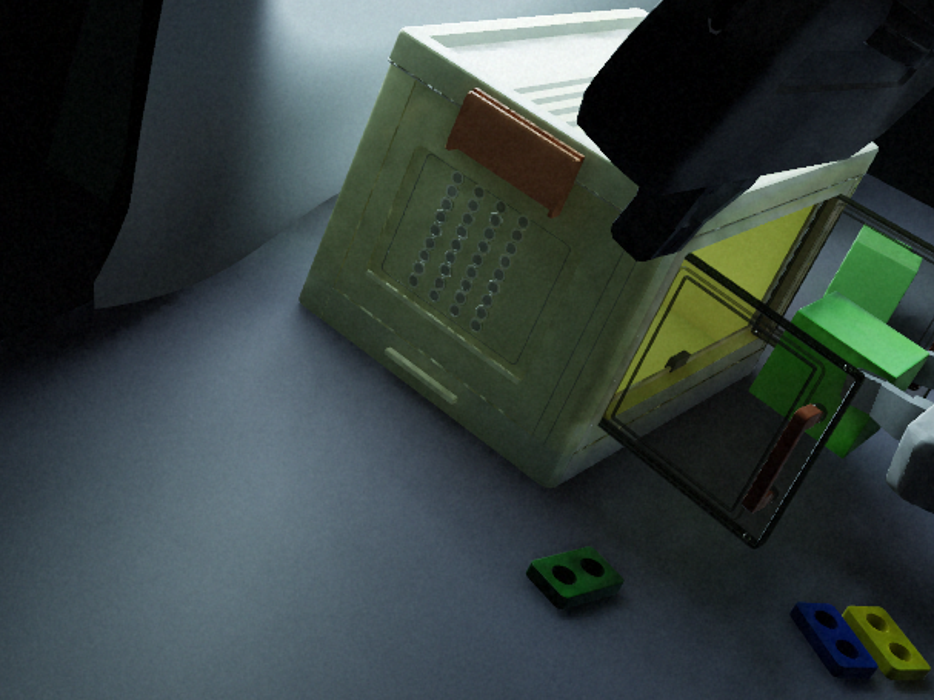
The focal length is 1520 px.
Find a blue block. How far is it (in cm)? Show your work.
Location: (831, 645)
Endpoints: (804, 601), (860, 678)
Size in pixels = sqrt((860 - 804)^2 + (678 - 601)^2) = 95 px
True size: about 4.6 cm
Depth = focal length * true size / size in pixels = 1520 * 4.6 / 95 = 73.6 cm
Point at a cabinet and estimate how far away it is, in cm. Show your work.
Location: (428, 191)
Endpoints: (329, 219), (864, 379)
Size in pixels = sqrt((864 - 329)^2 + (379 - 219)^2) = 558 px
True size: about 29.1 cm
Depth = focal length * true size / size in pixels = 1520 * 29.1 / 558 = 79.3 cm
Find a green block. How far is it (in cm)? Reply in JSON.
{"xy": [545, 574], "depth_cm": 69.9}
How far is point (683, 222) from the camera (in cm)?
50.3
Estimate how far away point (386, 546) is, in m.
0.687
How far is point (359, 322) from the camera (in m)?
0.824
